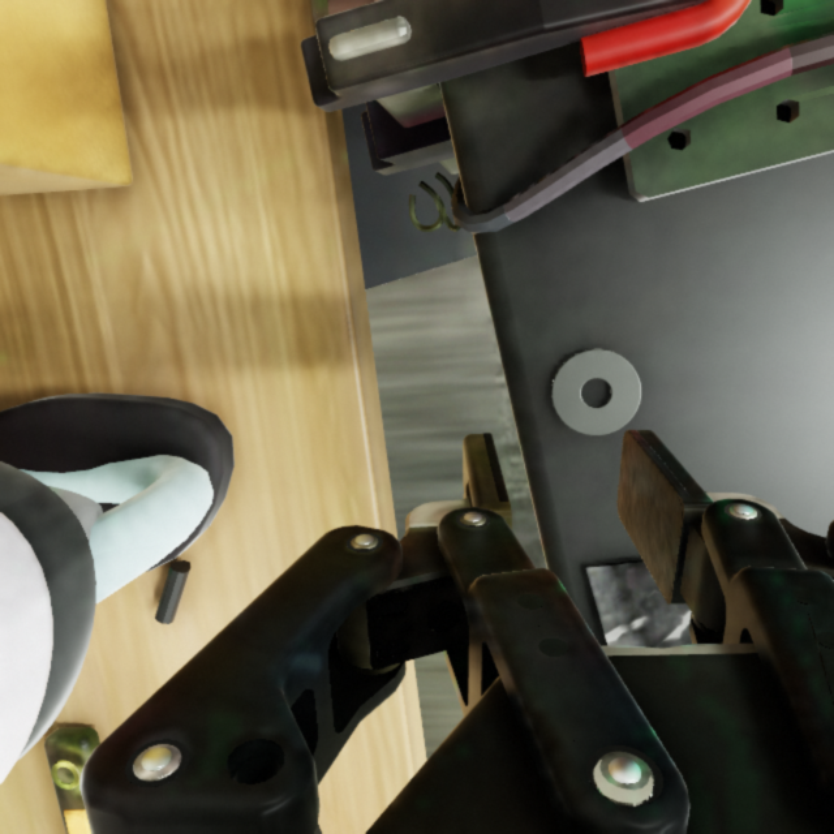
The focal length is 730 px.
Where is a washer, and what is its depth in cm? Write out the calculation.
Pixel: (568, 387)
Opposite edges: (551, 392), (640, 392)
Apparent size = 640 − 551 = 89 px
Real size ≈ 2.5 cm
Distance = focal length × real size ÷ apparent size = 730 × 2.5 ÷ 89 = 20.5 cm
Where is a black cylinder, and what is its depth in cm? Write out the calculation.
Pixel: (168, 617)
Opposite edges: (162, 624), (182, 560)
Apparent size = √((182 − 162)² + (624 − 560)²) = 67 px
Real size ≈ 3.0 cm
Distance = focal length × real size ÷ apparent size = 730 × 3.0 ÷ 67 = 32.7 cm
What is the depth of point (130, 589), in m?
0.35
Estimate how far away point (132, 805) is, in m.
0.07
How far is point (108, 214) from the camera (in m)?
0.31
